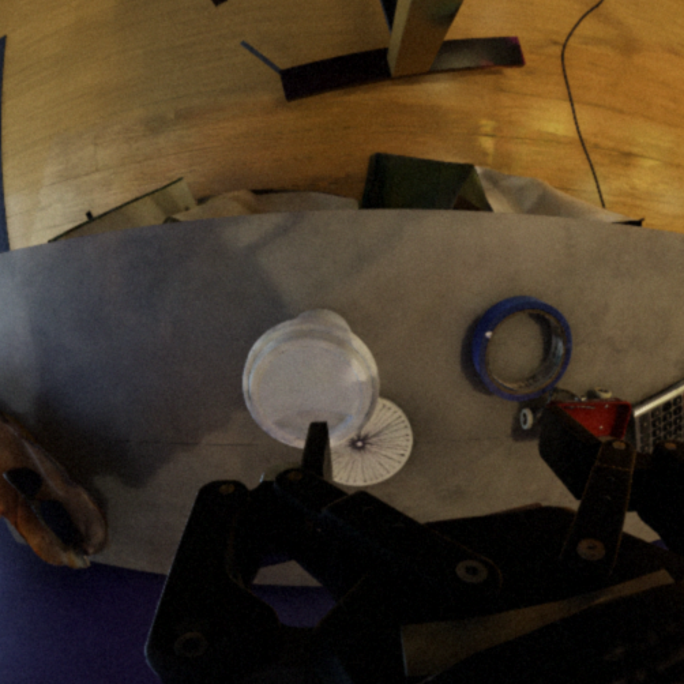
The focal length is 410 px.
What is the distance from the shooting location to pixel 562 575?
63 millimetres

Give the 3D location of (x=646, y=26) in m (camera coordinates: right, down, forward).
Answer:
(0.985, -1.047, 0.811)

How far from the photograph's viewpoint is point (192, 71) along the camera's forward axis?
930 mm

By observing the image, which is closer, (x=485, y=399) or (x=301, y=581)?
(x=485, y=399)

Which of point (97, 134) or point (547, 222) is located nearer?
point (547, 222)

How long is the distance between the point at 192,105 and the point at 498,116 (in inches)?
32.70

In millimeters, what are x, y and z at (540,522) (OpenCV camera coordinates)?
(46, 42, 82)

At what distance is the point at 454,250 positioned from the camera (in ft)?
1.120

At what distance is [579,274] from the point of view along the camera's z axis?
0.344m

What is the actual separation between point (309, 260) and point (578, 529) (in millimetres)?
307

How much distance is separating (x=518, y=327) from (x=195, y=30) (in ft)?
3.827

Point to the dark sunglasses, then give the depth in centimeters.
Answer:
(19, 476), 39.3 centimeters

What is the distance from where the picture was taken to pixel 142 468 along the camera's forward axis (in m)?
0.417

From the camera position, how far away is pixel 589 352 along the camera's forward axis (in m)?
0.367

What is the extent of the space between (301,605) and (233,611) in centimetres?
50.3

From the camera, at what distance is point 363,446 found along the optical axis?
1.281 feet

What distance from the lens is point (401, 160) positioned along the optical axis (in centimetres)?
84.1

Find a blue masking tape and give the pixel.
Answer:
(496,387)

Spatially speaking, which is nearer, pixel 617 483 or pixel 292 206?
pixel 617 483
